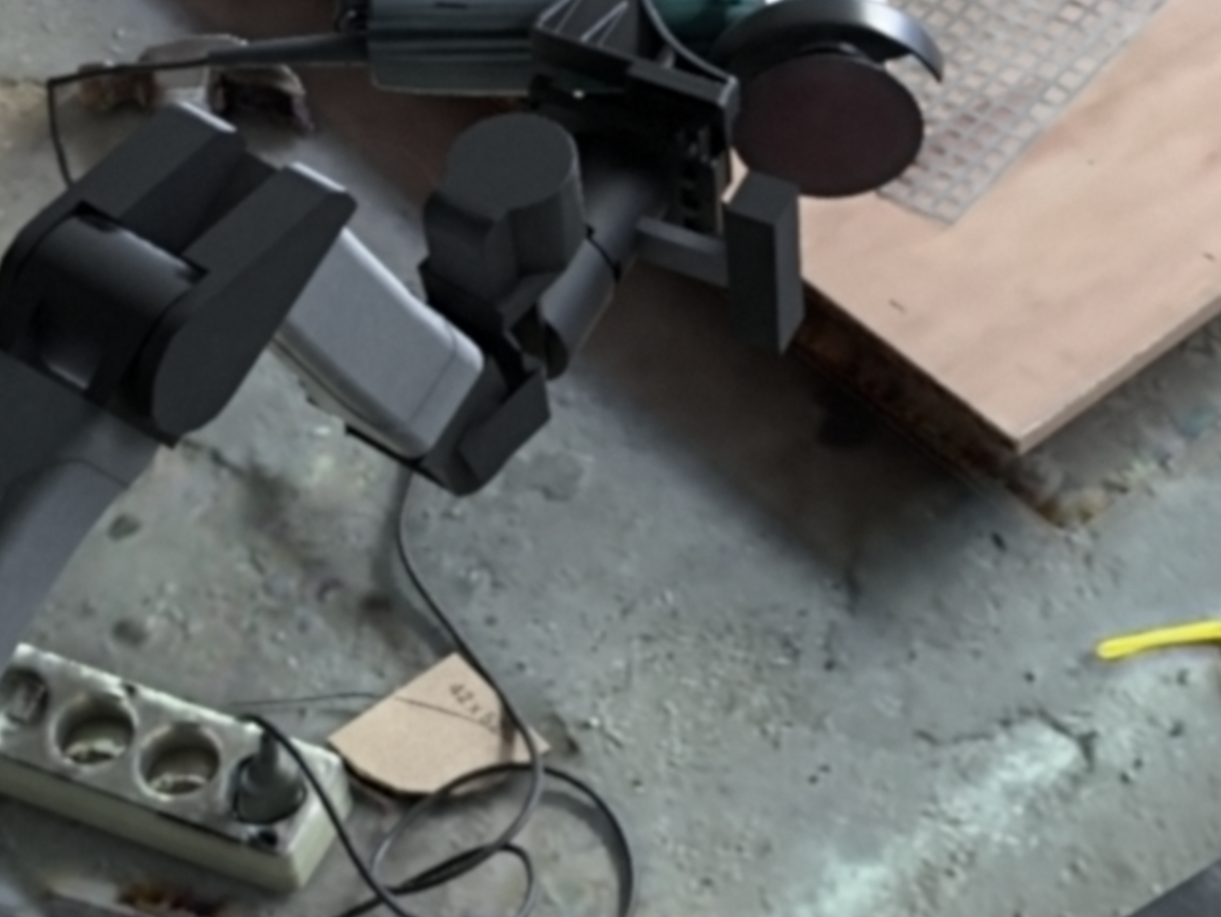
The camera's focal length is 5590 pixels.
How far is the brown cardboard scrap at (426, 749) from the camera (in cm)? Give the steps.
Real size ≈ 7.0 cm
Opposite edges: (378, 782), (499, 702)
Size in the image = sqrt((499 - 378)^2 + (782 - 702)^2) = 145 px
Depth = focal length * real size / size in the image = 5590 * 7.0 / 145 = 269.9 cm
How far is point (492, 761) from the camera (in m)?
2.605
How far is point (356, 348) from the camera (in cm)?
234.5
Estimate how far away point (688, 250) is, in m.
2.504
